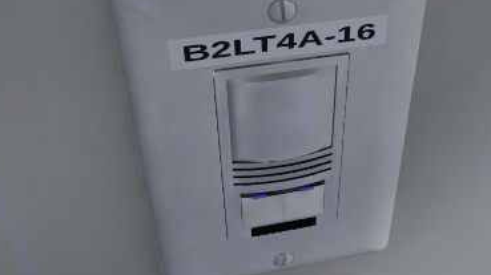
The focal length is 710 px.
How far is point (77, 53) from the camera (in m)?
0.16
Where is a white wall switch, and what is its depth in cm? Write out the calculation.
Pixel: (313, 45)
Endpoints: (133, 131), (409, 105)
Span in the image = √((409 - 133)² + (131 - 105)²) = 277 px
True span ≈ 7.4 cm
Depth = focal length × true span / span in the image = 710 × 7.4 / 277 = 19.0 cm
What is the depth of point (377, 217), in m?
0.23
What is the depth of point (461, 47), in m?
0.20
